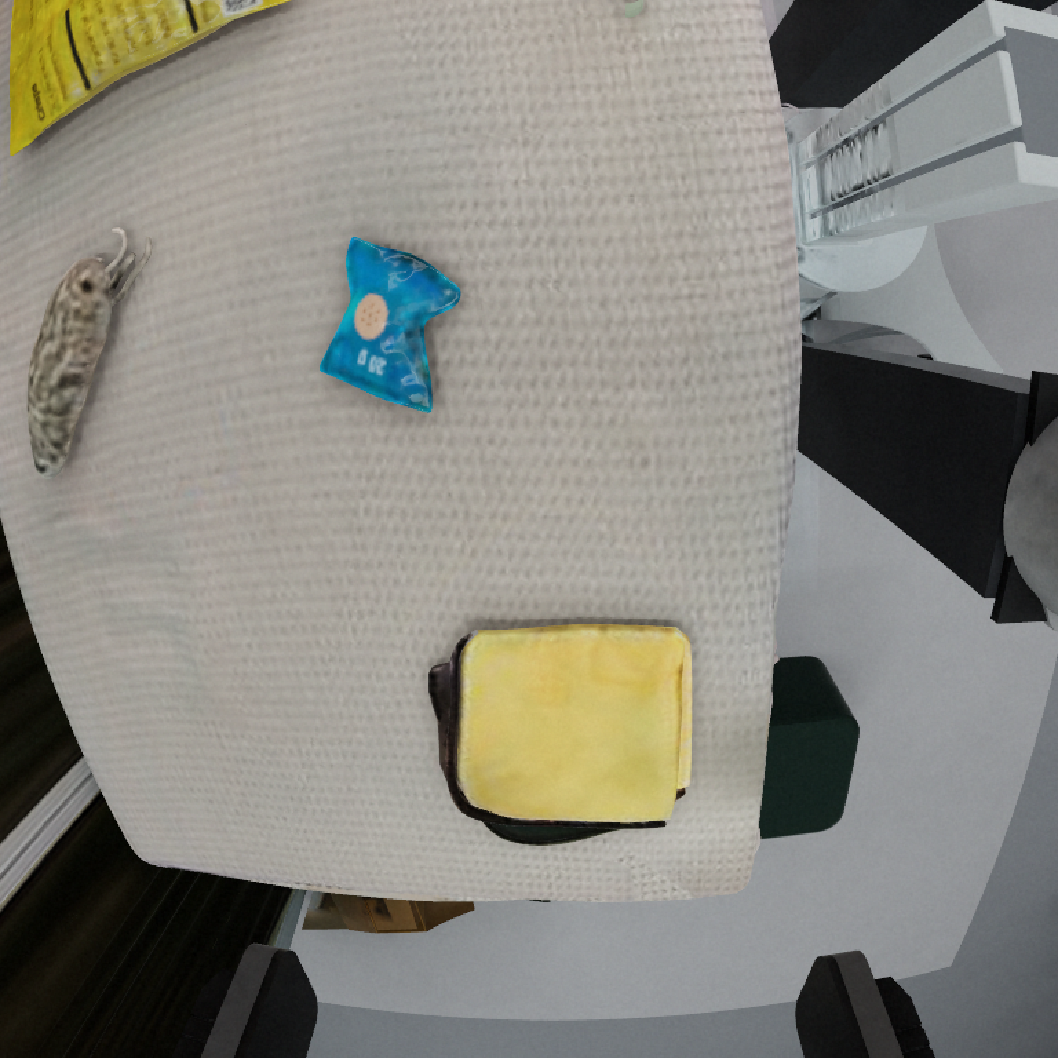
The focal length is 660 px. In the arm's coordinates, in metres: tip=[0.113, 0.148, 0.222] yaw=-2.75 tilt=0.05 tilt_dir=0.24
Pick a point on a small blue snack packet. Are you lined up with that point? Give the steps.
Small blue snack packet: pixel (375, 342)
Going straight down, the gripper lands at: (590, 495)
Error right in the image ≈ -0.115 m
Error up in the image ≈ 0.090 m
Image right, in the arm's axes = (cos(yaw), sin(yaw)) = (cos(-2.75), sin(-2.75)) = (-0.924, -0.382)
Image up, in the arm's axes = (-sin(yaw), cos(yaw)) = (0.382, -0.924)
Move = error right × image right + error up × image up = -0.115 × (-0.924, -0.382) + 0.090 × (0.382, -0.924) = (0.141, -0.039) m
Goal = tip + move = (0.113, 0.148) + (0.141, -0.039) = (0.254, 0.109) m
Length of the move = √(0.141² + (-0.039)²) = 0.146 m
Lined up (within 0.02 m)? 0.146 ≥ 0.02, so no
